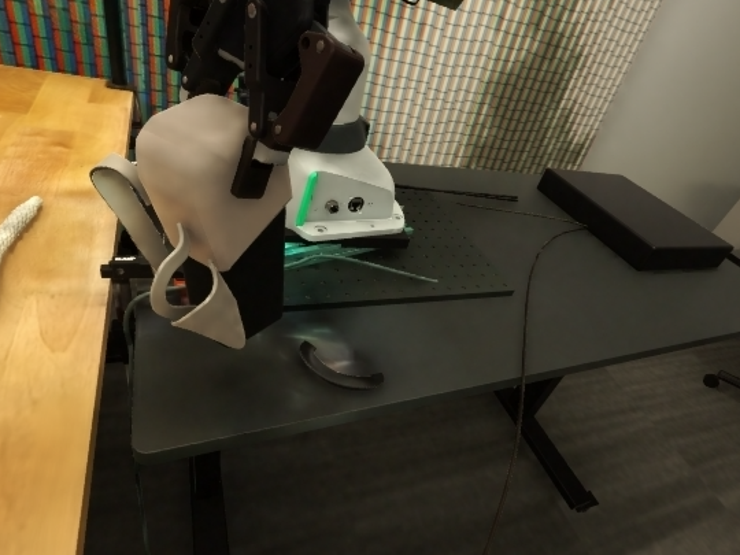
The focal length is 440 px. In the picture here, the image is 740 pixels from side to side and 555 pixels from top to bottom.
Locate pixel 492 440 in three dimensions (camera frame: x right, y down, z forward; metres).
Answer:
(0.385, 0.508, 1.360)

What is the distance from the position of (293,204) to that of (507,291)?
333 millimetres

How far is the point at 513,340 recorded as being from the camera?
1.890ft

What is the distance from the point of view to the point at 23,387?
391 millimetres

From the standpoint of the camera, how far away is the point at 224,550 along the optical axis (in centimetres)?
90.6

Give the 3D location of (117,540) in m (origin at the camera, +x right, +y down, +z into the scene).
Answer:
(-0.528, 0.552, 0.942)

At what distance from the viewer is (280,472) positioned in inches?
44.58

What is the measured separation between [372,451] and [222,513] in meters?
0.426

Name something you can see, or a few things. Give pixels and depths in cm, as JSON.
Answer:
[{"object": "dark grey crescent", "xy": [352, 380], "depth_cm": 44.8}, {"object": "flat black box", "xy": [661, 239], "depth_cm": 83.1}, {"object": "headset", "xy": [210, 133], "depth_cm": 25.0}]

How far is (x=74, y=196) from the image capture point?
61.5 cm

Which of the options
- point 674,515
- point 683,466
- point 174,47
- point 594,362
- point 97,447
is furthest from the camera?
point 683,466

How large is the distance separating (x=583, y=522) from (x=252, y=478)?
915 millimetres

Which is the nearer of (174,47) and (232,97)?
(174,47)

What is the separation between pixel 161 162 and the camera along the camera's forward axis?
25.5 centimetres

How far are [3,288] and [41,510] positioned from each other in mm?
256

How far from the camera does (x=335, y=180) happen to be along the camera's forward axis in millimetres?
554

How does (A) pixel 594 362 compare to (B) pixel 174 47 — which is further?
(A) pixel 594 362

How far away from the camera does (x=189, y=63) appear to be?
27.1cm
